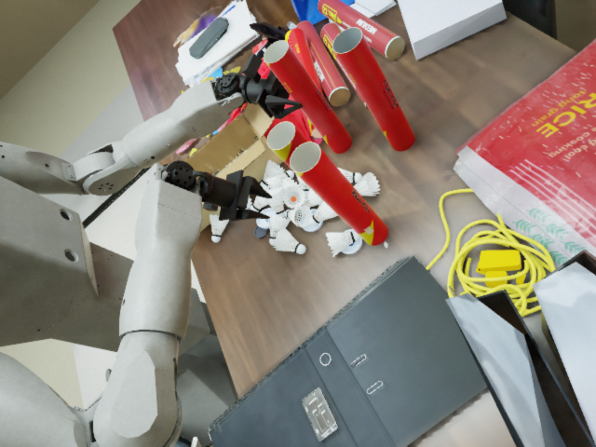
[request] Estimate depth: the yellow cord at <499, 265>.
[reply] 80 centimeters
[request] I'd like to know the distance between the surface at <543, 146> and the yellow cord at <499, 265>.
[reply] 25 centimeters
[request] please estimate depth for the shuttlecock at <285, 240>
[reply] 105 centimeters
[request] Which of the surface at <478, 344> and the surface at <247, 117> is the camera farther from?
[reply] the surface at <247, 117>
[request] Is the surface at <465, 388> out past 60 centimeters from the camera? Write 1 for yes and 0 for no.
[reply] 1
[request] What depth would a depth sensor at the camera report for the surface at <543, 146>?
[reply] 84 centimeters
